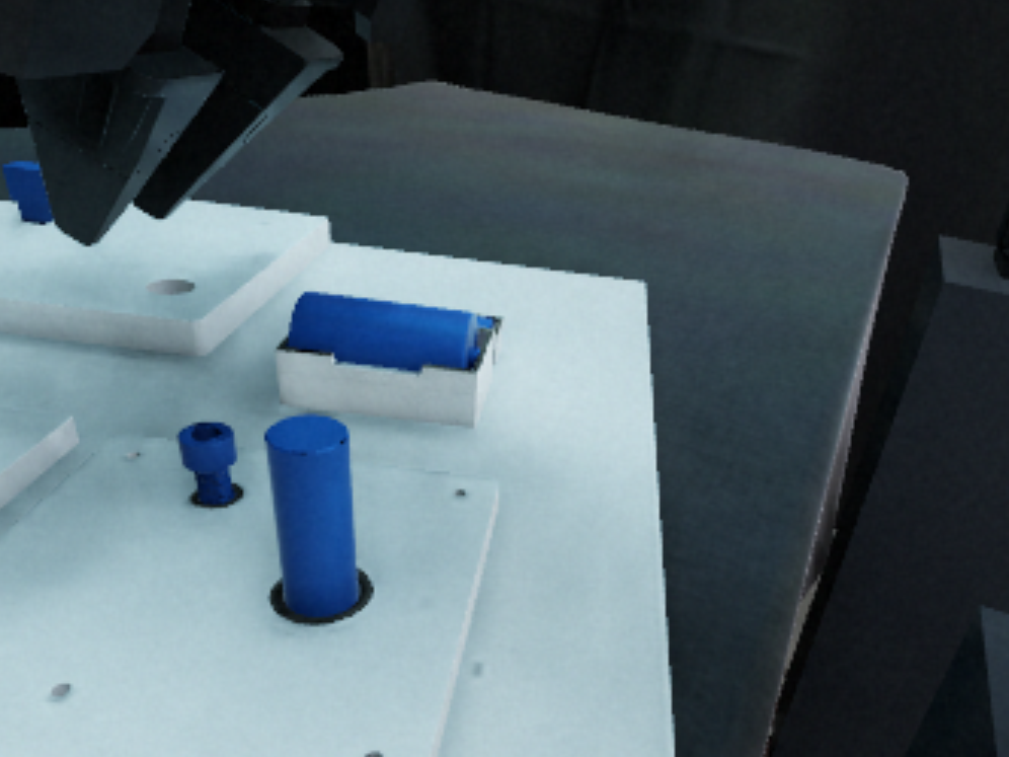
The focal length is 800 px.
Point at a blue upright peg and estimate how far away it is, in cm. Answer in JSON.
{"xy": [314, 503], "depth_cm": 15.9}
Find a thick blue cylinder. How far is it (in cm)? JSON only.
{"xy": [323, 317], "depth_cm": 26.2}
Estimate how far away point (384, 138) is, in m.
0.70
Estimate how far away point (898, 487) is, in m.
0.61
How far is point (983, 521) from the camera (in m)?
0.60
